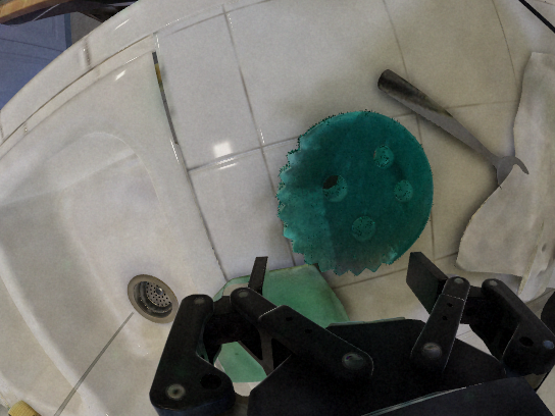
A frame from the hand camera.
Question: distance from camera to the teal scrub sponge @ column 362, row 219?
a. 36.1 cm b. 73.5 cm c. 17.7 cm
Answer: c. 17.7 cm

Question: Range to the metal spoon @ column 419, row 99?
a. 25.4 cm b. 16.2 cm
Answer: b. 16.2 cm

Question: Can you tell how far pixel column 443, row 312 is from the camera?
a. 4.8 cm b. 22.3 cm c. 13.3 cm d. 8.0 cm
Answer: d. 8.0 cm

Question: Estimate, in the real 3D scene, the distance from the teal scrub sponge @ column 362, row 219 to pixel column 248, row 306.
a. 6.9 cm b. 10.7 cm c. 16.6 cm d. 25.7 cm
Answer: b. 10.7 cm

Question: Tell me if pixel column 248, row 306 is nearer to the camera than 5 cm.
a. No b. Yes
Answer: a. No

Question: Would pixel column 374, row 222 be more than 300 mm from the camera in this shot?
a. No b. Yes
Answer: a. No

